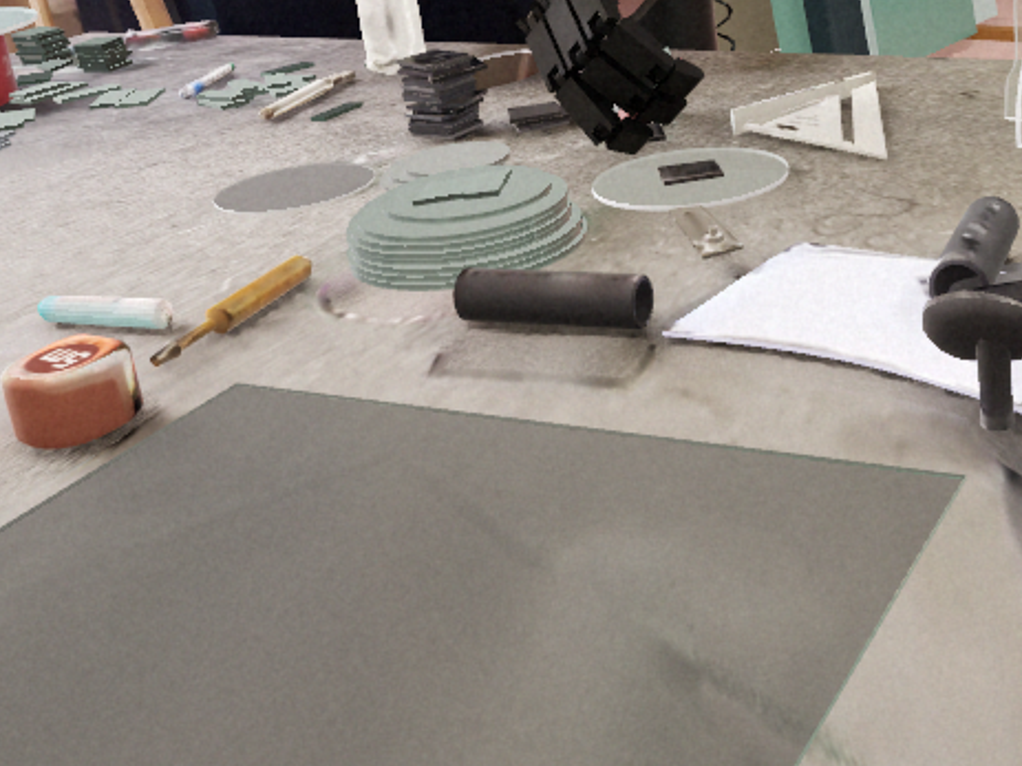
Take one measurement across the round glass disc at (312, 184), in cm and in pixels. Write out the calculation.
Physical size ≈ 14.6 cm
Opposite edges: (214, 201), (374, 174)
Size in pixels = √((374 - 214)² + (201 - 174)²) = 162 px
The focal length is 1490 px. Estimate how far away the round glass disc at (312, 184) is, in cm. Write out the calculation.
Depth = focal length × physical size / size in pixels = 1490 × 14.6 / 162 = 134.3 cm
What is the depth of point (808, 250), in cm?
108.6
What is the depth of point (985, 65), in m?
1.580
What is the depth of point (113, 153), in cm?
159.0
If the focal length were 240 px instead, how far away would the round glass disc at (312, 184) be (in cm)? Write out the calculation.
Depth = focal length × physical size / size in pixels = 240 × 14.6 / 162 = 21.6 cm
